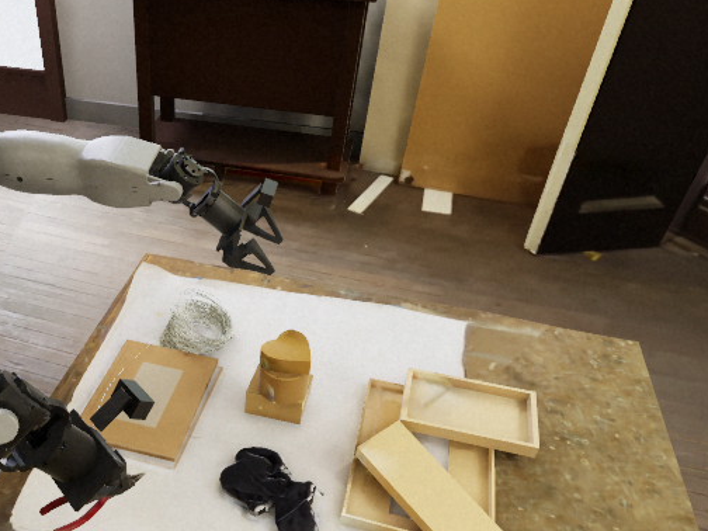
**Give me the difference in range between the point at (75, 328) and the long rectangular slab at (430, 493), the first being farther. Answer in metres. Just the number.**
1.36

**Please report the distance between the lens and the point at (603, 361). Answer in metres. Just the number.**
1.32

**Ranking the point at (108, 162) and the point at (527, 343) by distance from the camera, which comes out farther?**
point at (527, 343)

